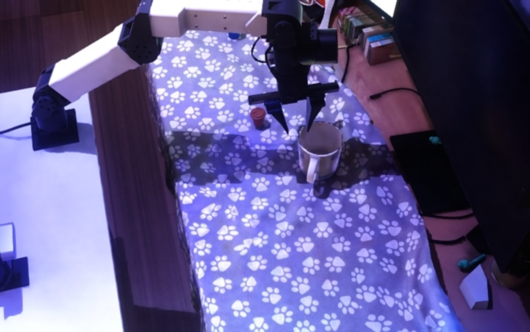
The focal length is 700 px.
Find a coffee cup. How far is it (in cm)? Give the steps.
Location: (324, 146)
Edge pixels: (320, 121), (320, 179)
Span in pixels = 179 - 121 = 58 px
Actual span ≈ 11.6 cm
Distance = focal length · actual span / span in pixels = 700 · 11.6 / 58 = 140.0 cm
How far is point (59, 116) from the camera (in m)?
1.41
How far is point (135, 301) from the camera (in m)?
2.07
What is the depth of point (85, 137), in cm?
146.5
